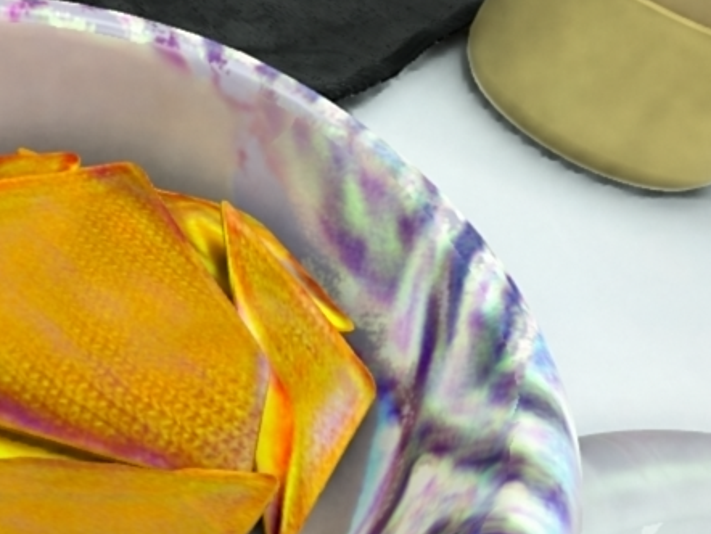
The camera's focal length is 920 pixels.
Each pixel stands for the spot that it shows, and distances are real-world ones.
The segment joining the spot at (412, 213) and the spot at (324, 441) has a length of 45 millimetres.
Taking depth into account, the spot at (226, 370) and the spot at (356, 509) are 32 millimetres apart.
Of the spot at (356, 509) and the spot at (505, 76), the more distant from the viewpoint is the spot at (505, 76).
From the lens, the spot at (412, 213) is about 171 millimetres away.
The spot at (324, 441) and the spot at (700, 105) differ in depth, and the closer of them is the spot at (324, 441).
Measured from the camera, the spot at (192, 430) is 131 millimetres away.
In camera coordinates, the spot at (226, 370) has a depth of 143 millimetres.
